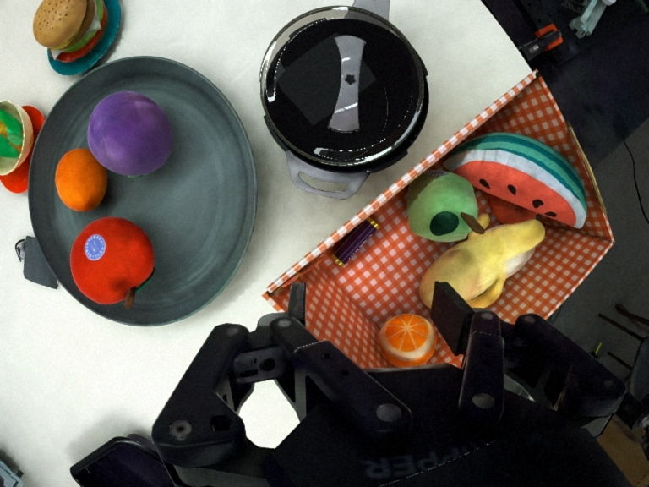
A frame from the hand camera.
Operator: Give the depth of the purple round toy at (x=130, y=121) relative to the camera. In cm, please.
Robot: 19.8
Operator: Give the depth of the green toy food at (x=447, y=212) relative to the camera. In cm, please.
Robot: 22.4
Operator: Give the depth of the toy burger top bun at (x=54, y=24) relative to the camera. In cm, please.
Robot: 18.2
Operator: Give the depth of the halved orange toy at (x=416, y=339) relative to the camera. In cm, please.
Robot: 27.6
Operator: Give the depth of the surface at (x=93, y=467) relative to the camera. In cm, please.
Robot: 36.5
Operator: Give the depth of the surface at (x=612, y=118) relative to the camera. In cm, please.
Robot: 34.4
Operator: distance from the green toy food at (x=447, y=212) to the toy burger top bun at (x=54, y=24)? In cm, please.
Robot: 37.6
Operator: depth from camera for the surface at (x=594, y=196)
In cm, please.
Robot: 22.0
